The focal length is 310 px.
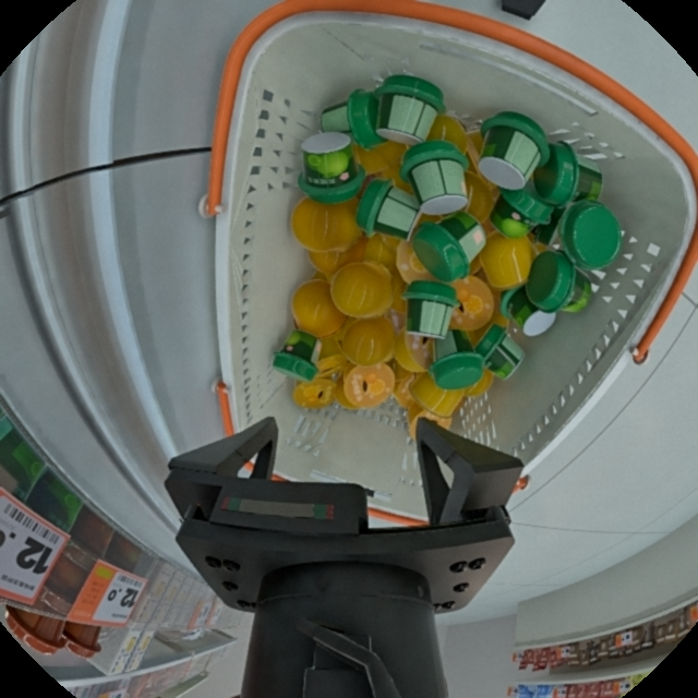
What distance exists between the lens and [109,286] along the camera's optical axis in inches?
5.26

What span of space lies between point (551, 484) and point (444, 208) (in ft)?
2.504

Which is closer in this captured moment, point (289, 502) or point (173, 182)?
point (289, 502)

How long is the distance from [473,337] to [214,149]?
0.324 metres

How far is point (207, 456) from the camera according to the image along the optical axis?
0.100 metres

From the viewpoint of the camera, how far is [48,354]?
100 millimetres

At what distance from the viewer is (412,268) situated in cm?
27.5

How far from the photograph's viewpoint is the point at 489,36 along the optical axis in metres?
0.085

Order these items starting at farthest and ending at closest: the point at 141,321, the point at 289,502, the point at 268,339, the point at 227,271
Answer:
the point at 268,339 → the point at 227,271 → the point at 141,321 → the point at 289,502

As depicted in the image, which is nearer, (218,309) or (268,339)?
(218,309)

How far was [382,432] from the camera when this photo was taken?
44.5 centimetres

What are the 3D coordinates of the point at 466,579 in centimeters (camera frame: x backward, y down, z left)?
(-7.7, 7.8, -4.0)

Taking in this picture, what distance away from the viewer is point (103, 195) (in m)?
0.104

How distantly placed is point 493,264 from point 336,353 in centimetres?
21.3

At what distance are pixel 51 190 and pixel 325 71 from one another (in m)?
0.206

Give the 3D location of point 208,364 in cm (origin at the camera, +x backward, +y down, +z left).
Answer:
(-27.7, 1.5, 13.7)

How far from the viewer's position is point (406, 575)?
68mm
